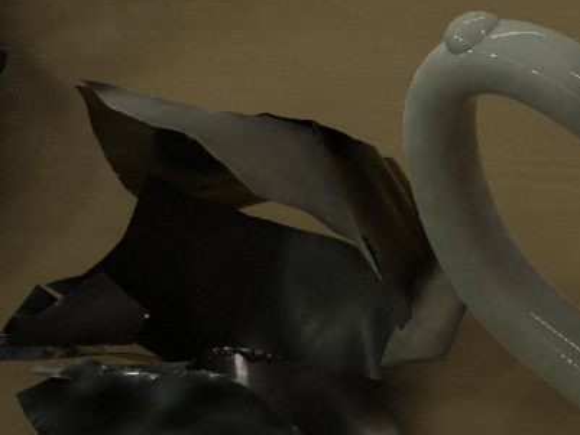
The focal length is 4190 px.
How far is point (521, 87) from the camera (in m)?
0.606
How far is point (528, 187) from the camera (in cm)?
73.0
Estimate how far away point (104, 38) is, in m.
0.779
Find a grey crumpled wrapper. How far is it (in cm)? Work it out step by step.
Position in the image: (232, 320)
Edges: (96, 263), (458, 327)
Size in pixels = √((458 - 96)² + (327 - 263)²) = 368 px
Real size ≈ 5.9 cm
Depth = focal length × real size / size in pixels = 4190 × 5.9 / 368 = 67.2 cm
